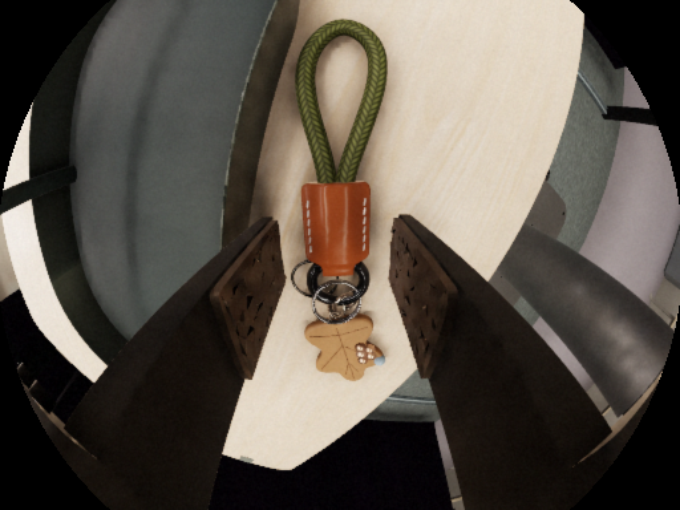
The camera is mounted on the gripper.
Seen from the camera, the keychain at 332,250 lies at a depth of 89 millimetres.
Point 175,246 lies at a distance from the keychain at 332,250 of about 81 millimetres.
From the viewpoint of this photo, point 298,461 is 236 millimetres away.
Measured point to point, point 298,461 and point 339,391 are 217 millimetres apart.
From point 349,59 to point 428,408 it is 2017 millimetres.
